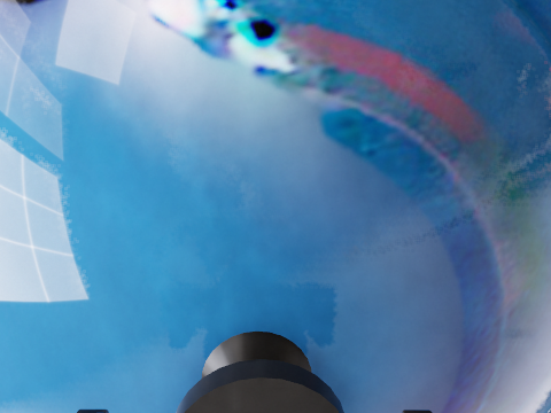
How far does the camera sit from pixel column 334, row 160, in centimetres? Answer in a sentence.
Pixel column 334, row 160 appears at a camera distance of 16.6 cm.
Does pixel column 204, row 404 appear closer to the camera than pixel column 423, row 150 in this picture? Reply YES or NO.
YES
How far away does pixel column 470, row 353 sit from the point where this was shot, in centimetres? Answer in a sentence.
The camera depth at pixel column 470, row 353 is 18.9 cm.
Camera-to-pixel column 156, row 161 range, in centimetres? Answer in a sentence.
From the lens, pixel column 156, row 161 is about 16.3 cm away.
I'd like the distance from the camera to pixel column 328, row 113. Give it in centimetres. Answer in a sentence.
Pixel column 328, row 113 lies at roughly 16.7 cm from the camera.
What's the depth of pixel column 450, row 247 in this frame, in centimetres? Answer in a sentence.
The distance from the camera to pixel column 450, row 247 comes out to 17.7 cm.
